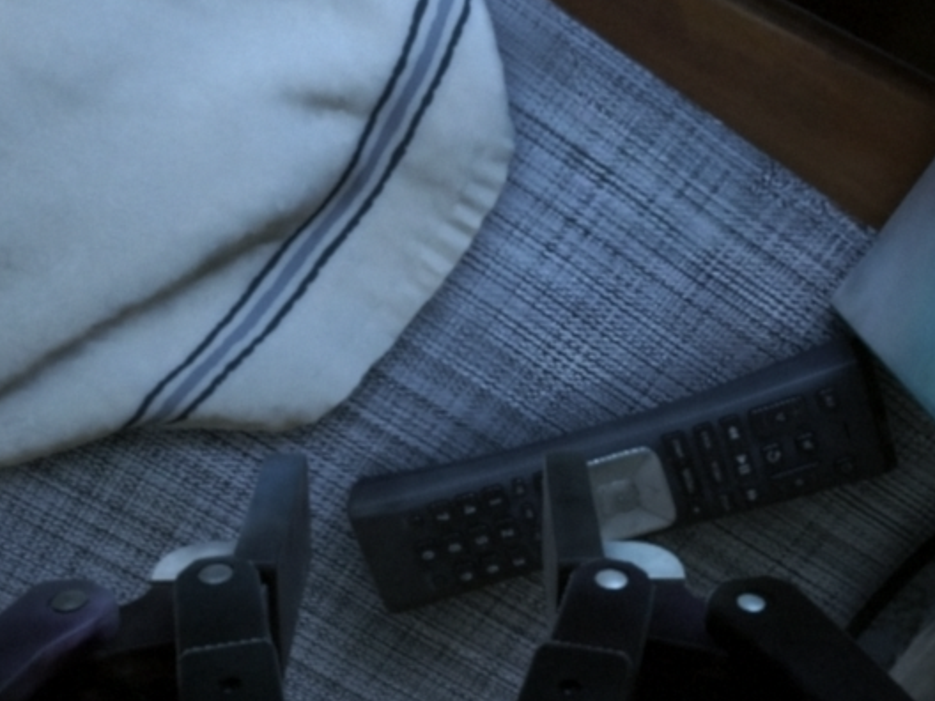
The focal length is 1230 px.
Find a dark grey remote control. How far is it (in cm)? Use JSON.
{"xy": [723, 471], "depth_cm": 42.0}
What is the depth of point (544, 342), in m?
0.433
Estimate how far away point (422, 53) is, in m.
0.388
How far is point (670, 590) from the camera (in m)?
0.177
